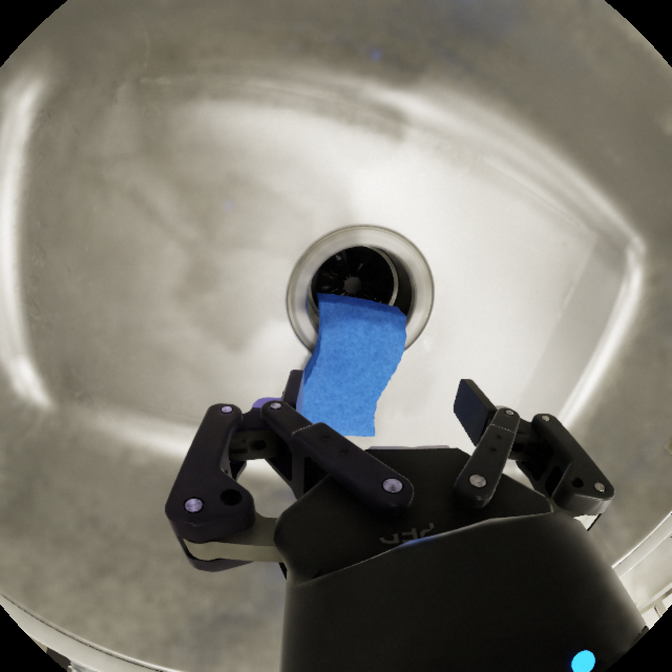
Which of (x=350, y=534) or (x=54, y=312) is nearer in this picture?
(x=350, y=534)

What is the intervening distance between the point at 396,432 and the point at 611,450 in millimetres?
306

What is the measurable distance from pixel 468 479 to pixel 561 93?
21.7 centimetres

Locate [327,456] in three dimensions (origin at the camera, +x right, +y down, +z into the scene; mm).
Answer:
(-3, 34, 80)

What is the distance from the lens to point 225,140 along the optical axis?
0.160 m

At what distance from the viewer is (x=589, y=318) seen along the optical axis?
257 mm

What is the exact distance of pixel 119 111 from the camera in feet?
0.432

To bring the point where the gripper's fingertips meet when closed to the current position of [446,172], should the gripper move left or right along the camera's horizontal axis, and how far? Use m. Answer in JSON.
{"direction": "right", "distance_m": 0.056}

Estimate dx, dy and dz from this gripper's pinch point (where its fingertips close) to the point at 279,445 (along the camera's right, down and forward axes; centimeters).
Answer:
(-4.8, 1.7, -6.0)

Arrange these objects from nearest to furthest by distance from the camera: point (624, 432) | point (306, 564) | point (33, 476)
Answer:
point (306, 564), point (33, 476), point (624, 432)

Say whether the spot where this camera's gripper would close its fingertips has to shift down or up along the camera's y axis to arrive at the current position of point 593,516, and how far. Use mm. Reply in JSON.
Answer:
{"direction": "down", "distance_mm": 35}

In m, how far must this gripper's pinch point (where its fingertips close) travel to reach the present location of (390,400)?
0.108

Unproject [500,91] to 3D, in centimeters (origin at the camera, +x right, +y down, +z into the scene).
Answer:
(11.1, -16.5, 12.9)

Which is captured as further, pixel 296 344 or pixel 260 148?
pixel 296 344

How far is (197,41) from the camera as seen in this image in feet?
0.369

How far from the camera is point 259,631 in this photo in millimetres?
134

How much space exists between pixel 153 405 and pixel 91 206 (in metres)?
0.185

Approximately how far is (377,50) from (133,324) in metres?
0.272

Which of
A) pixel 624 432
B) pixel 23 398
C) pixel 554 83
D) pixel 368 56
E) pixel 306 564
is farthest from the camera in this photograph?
pixel 624 432

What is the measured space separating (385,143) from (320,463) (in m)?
0.197

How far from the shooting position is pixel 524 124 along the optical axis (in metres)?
0.149

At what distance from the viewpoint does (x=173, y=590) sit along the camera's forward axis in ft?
0.460

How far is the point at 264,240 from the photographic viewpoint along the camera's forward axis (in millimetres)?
199

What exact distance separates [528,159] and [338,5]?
0.181 meters

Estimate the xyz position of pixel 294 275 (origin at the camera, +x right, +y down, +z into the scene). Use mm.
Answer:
(-31, -45, 217)

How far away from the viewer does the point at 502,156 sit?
0.580ft
